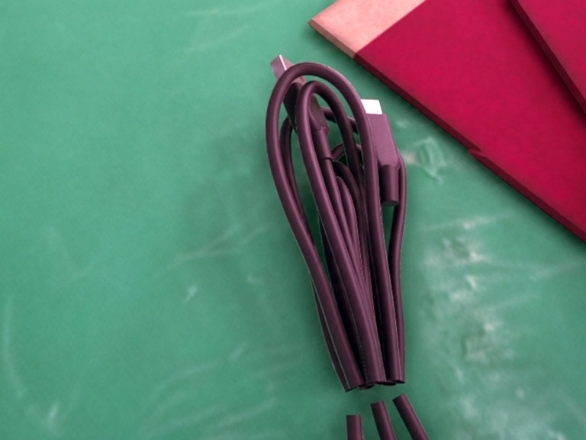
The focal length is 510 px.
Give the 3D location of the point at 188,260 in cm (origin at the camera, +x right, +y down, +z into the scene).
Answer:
(-3.2, 1.2, 15.4)

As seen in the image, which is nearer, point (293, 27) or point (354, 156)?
point (354, 156)

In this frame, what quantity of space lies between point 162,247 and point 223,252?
0.019 meters

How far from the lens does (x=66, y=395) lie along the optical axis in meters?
0.137

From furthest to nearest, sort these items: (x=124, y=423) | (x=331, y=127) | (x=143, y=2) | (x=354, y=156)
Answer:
(x=143, y=2) → (x=331, y=127) → (x=354, y=156) → (x=124, y=423)

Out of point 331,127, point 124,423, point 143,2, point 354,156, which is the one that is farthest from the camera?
point 143,2

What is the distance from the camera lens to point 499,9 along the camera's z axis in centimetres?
19.5

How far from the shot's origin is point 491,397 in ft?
0.455

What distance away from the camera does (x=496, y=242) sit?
159 mm

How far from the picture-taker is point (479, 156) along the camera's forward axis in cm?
16.7

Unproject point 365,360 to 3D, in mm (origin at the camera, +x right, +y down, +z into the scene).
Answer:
(18, 35, 125)

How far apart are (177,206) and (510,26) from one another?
0.140 meters

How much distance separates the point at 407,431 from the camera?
135 millimetres

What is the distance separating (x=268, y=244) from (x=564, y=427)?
96 mm

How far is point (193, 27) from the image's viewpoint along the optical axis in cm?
19.5

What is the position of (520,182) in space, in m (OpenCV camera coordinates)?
(0.073, -0.012, 0.162)

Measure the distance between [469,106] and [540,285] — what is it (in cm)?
6.4

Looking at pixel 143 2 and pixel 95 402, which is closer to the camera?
pixel 95 402

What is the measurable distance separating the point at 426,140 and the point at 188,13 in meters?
0.104

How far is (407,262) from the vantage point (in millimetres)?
155

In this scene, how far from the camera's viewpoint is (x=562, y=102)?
176 mm

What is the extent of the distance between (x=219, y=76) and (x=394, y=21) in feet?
0.227
